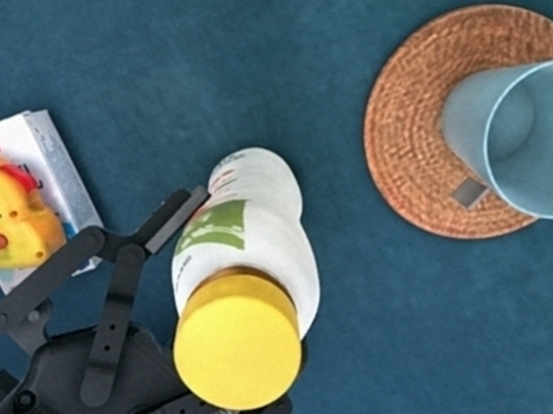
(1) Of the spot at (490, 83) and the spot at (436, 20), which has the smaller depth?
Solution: Closer: the spot at (490, 83)
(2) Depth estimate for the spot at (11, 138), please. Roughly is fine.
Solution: 33 centimetres, roughly.
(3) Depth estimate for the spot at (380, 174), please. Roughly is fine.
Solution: 38 centimetres from the camera.
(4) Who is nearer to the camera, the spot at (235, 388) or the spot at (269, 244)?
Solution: I'd say the spot at (235, 388).
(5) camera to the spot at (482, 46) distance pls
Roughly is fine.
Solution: Close to 36 centimetres.
